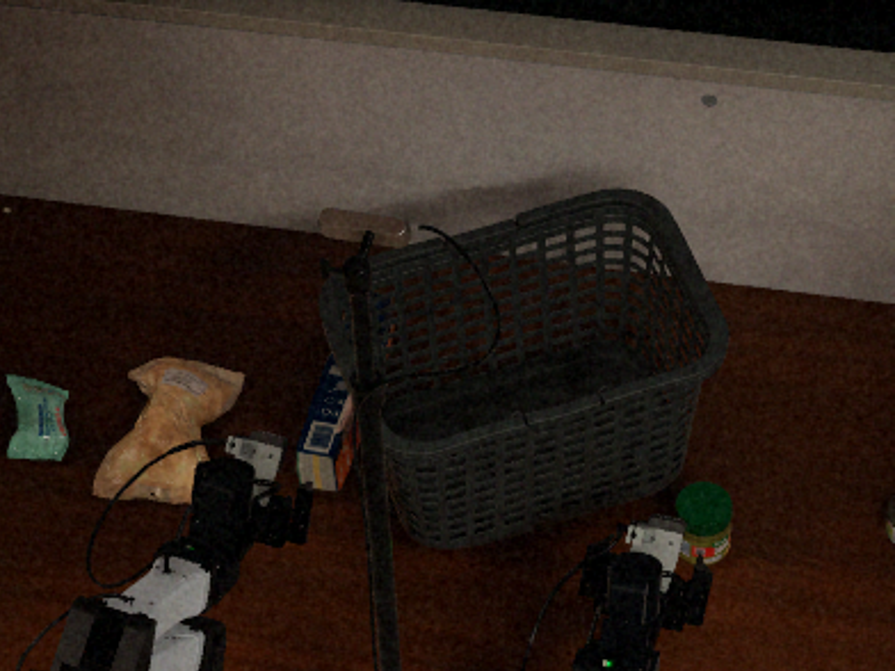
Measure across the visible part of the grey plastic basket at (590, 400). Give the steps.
Physical span ≈ 36.2 cm
Edges: (502, 221), (589, 513)
Apparent span = √((589 − 502)² + (513 − 221)²) = 305 px
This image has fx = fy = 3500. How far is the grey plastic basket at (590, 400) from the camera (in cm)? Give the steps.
Depth = focal length × physical span / apparent span = 3500 × 36.2 / 305 = 415.4 cm
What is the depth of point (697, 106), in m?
4.160
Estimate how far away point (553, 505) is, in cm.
412.6
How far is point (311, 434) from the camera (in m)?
4.215
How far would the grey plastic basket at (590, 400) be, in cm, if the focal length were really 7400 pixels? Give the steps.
Depth = focal length × physical span / apparent span = 7400 × 36.2 / 305 = 878.3 cm
